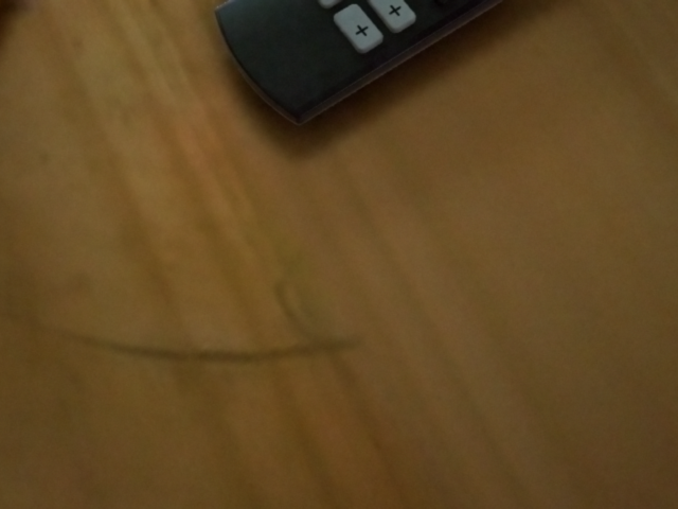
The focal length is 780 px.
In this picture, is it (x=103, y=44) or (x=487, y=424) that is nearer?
(x=487, y=424)

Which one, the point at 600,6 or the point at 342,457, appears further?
the point at 600,6

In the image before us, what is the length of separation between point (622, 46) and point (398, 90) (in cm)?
6.3

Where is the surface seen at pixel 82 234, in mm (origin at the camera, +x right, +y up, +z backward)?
(-61, 5, -186)

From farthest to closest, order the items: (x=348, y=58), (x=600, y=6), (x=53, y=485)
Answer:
(x=600, y=6), (x=348, y=58), (x=53, y=485)

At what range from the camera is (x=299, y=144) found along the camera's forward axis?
7.69 inches

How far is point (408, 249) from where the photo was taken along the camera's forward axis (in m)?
0.187

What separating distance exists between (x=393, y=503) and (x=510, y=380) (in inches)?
1.51

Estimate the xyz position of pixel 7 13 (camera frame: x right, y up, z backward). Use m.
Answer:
(-0.087, 0.063, -0.205)

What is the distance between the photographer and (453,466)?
17.1cm

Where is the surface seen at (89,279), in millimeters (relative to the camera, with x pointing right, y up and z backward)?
(-58, -6, -182)

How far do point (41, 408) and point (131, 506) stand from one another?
1.17 inches

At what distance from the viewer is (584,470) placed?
0.171 metres

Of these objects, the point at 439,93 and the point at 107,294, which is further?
the point at 439,93

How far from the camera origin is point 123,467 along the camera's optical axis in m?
0.169

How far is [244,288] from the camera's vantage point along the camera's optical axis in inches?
7.19

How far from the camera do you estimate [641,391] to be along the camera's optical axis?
0.178 metres

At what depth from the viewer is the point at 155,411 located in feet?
0.567

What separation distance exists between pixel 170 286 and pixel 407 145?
68 millimetres

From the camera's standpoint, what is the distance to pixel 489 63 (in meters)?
0.205

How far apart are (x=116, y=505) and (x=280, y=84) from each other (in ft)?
0.332

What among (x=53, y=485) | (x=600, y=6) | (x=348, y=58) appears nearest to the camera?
(x=53, y=485)

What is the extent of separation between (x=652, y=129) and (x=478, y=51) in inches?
1.95
